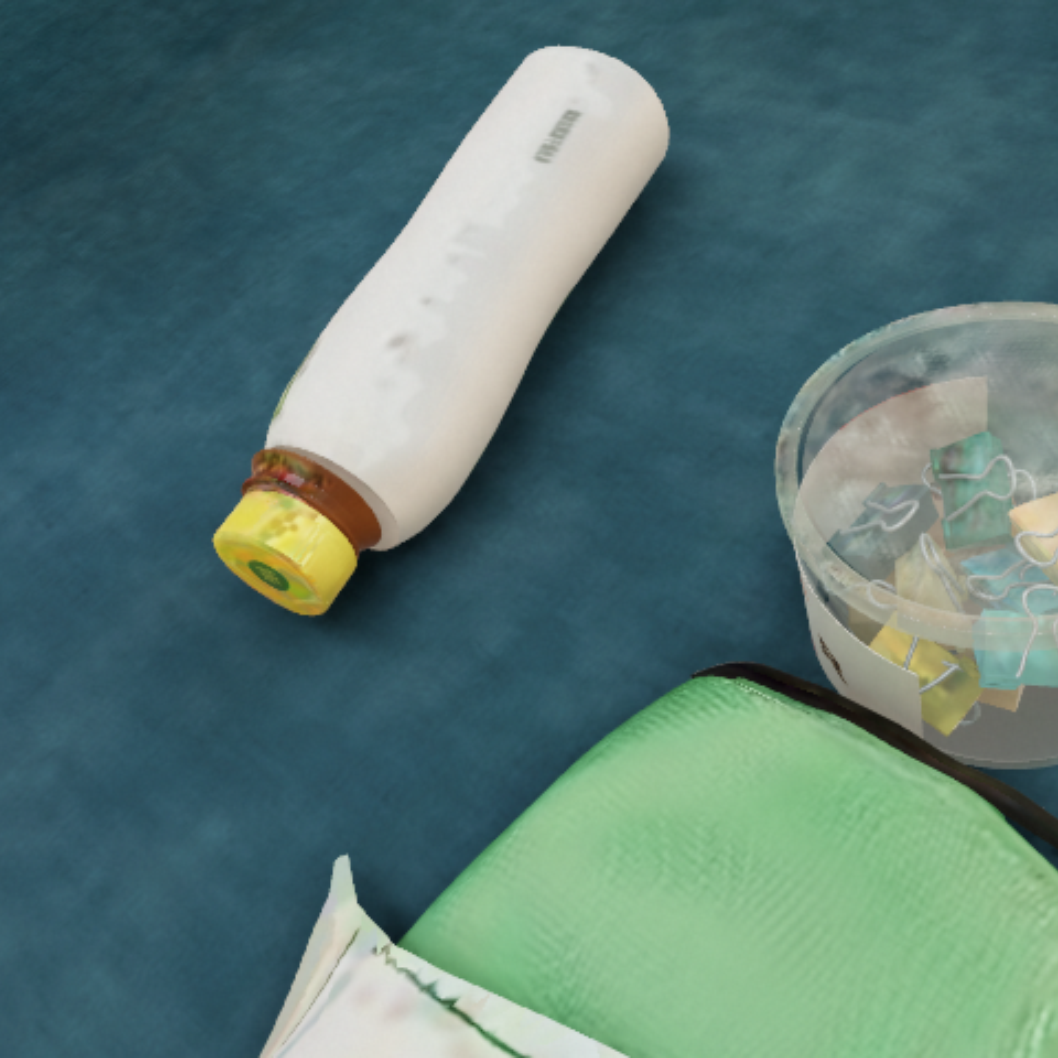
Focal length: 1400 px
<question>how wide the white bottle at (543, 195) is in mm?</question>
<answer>57</answer>
